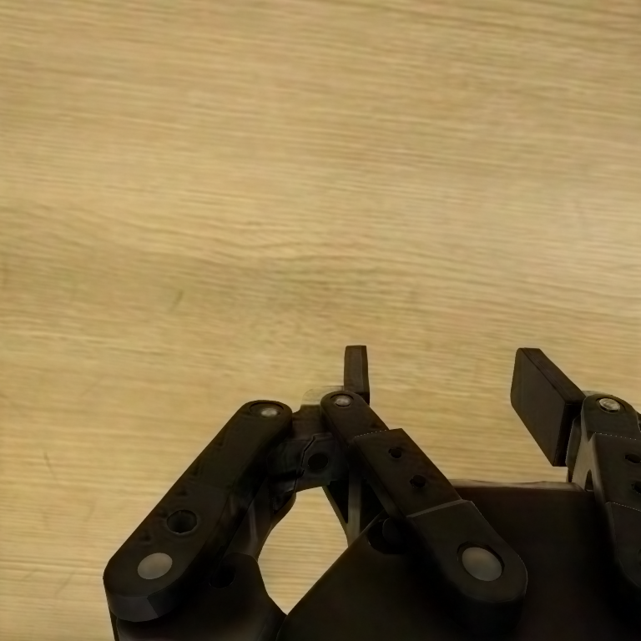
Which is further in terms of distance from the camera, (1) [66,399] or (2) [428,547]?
(1) [66,399]

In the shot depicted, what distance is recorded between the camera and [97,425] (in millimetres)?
286

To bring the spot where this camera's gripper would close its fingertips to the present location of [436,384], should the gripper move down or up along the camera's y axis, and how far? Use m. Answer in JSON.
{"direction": "down", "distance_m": 0.021}

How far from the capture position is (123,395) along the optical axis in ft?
0.924

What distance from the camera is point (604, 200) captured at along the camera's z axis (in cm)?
25.7

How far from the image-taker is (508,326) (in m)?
0.275

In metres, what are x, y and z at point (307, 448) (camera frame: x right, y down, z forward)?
(-0.003, 0.031, 0.115)

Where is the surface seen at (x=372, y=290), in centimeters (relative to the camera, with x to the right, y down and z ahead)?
(2.9, -1.7, 26.8)

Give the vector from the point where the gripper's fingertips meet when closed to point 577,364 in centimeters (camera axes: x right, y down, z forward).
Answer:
(11.2, 0.9, 11.3)

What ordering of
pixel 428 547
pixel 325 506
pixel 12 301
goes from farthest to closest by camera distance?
1. pixel 325 506
2. pixel 12 301
3. pixel 428 547

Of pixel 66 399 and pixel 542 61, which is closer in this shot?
pixel 542 61

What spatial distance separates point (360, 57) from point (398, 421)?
0.662ft

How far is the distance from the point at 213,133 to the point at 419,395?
18.6 cm

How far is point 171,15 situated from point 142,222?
0.333 feet

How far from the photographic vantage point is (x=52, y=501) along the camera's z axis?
0.982ft

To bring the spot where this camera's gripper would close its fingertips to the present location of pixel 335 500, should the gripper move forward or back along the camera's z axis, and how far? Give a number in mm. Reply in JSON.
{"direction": "back", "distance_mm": 51}

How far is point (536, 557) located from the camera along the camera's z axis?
0.077 m

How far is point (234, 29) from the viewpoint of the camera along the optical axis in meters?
0.233

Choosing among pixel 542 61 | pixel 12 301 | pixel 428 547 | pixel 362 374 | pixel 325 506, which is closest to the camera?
pixel 428 547

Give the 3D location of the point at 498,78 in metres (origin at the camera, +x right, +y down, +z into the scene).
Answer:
(0.090, -0.123, 0.241)

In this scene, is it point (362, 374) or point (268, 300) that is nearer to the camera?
point (362, 374)

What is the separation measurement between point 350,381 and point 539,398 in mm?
57

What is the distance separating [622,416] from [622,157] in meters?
0.196

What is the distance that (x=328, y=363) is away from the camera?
0.279 meters

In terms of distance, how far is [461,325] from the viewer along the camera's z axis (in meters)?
0.274

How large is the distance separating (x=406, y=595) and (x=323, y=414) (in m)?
0.053

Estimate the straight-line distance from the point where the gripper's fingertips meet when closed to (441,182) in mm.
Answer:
126
